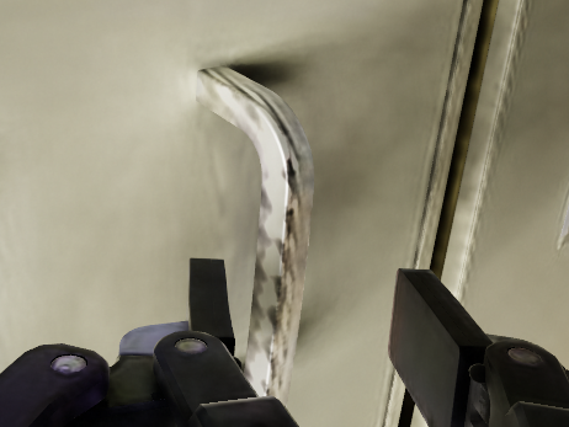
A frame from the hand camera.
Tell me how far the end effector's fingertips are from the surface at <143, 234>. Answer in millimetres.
39 mm.

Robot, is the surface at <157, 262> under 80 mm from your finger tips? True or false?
True.

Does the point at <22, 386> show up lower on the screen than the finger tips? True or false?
True.

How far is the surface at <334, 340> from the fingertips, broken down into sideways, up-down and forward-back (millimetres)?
20 mm right, 40 mm down, 62 mm forward.

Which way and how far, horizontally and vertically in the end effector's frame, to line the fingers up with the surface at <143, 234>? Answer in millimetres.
36 mm left, 14 mm up.

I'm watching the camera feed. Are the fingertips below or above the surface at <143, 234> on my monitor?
Below.

